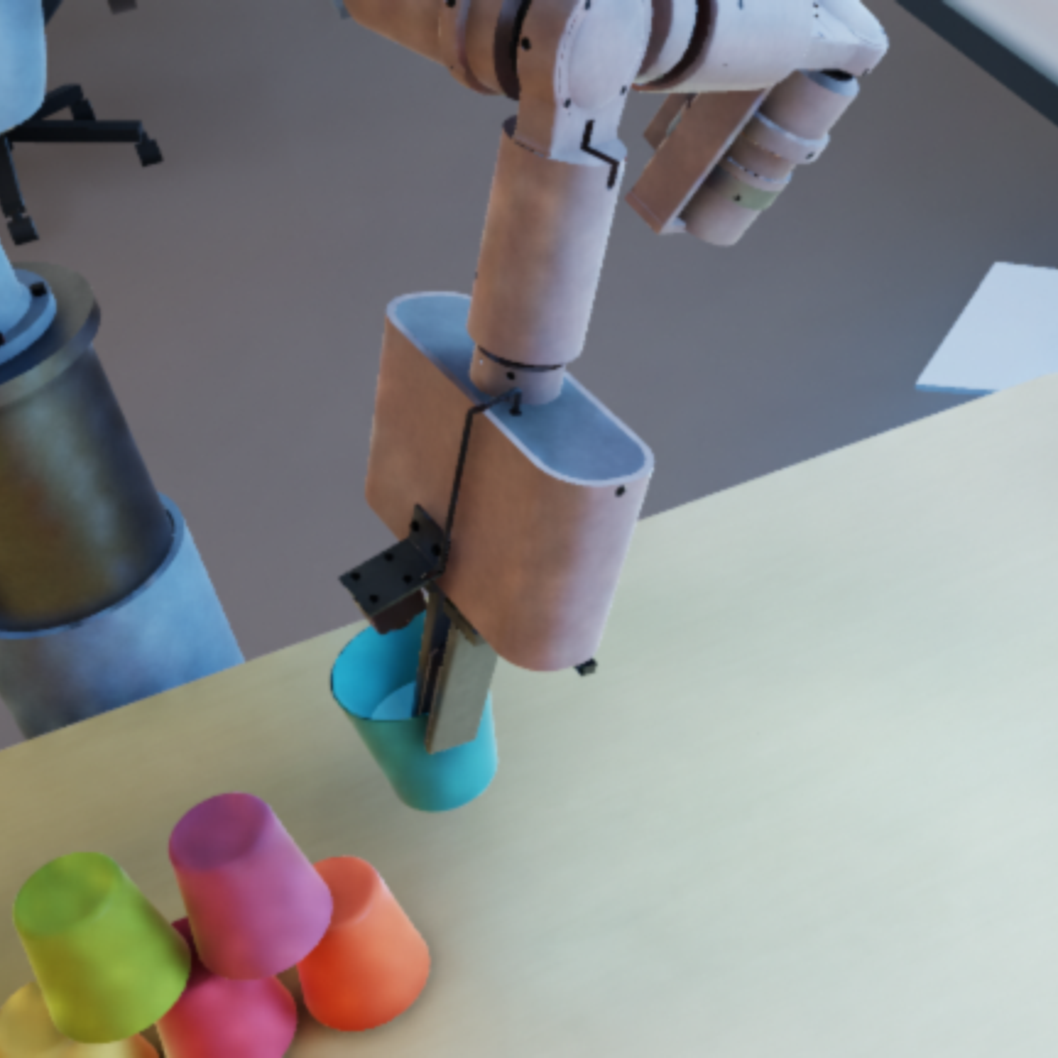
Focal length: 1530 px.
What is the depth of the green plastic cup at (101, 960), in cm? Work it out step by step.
Real span ≈ 10.0 cm
Edge pixels: (28, 879), (154, 1020)
Apparent span = sqrt((154 - 28)^2 + (1020 - 879)^2) = 189 px
Depth = focal length * real span / apparent span = 1530 * 10.0 / 189 = 81.0 cm
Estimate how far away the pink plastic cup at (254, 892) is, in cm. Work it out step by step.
Real span ≈ 10.0 cm
Edge pixels: (224, 793), (278, 971)
Apparent span = sqrt((278 - 224)^2 + (971 - 793)^2) = 186 px
Depth = focal length * real span / apparent span = 1530 * 10.0 / 186 = 82.3 cm
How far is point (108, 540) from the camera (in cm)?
109.0
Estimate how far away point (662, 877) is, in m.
0.946
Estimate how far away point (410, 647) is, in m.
0.775
